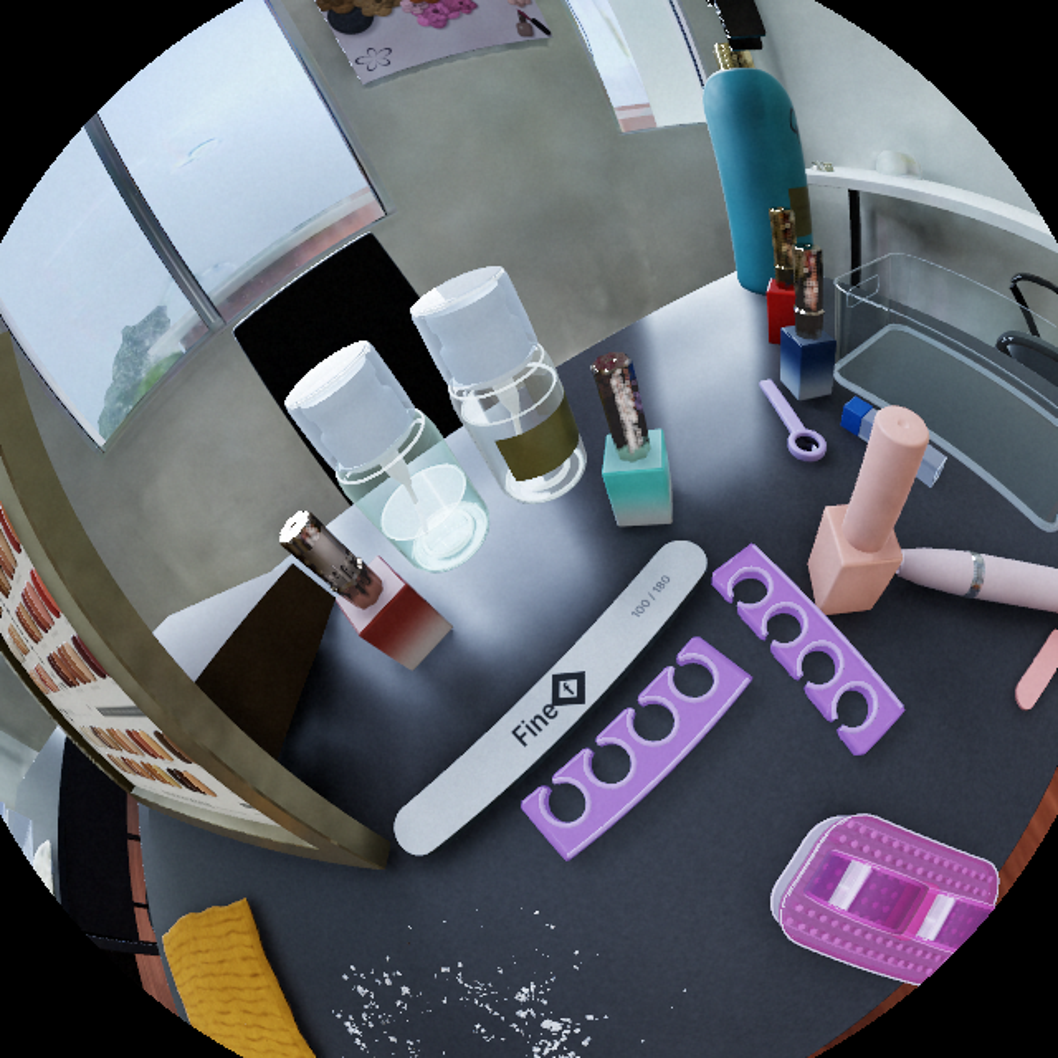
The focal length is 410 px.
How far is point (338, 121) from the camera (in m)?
0.57
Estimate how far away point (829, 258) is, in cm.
122.5
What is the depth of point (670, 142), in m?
0.91
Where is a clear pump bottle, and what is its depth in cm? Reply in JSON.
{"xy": [483, 351], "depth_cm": 15.5}
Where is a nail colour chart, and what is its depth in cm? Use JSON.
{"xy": [225, 721], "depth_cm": 9.1}
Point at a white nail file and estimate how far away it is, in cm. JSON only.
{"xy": [668, 574], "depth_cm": 16.3}
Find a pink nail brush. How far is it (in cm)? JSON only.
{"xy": [832, 858], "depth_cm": 6.4}
